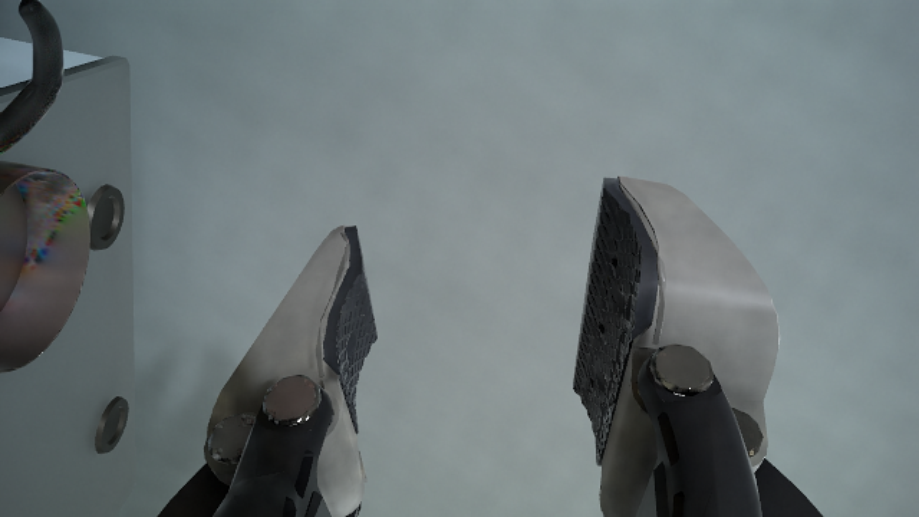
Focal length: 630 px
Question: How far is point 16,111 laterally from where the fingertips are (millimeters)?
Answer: left: 240 millimeters

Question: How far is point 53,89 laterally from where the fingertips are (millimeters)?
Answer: left: 229 millimeters

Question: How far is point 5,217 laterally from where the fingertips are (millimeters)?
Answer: left: 309 millimeters

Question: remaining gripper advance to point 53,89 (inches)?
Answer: 8.4 inches

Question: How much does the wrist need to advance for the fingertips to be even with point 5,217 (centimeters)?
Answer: 21.4 centimeters

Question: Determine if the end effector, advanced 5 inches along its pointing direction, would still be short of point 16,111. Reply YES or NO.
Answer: YES

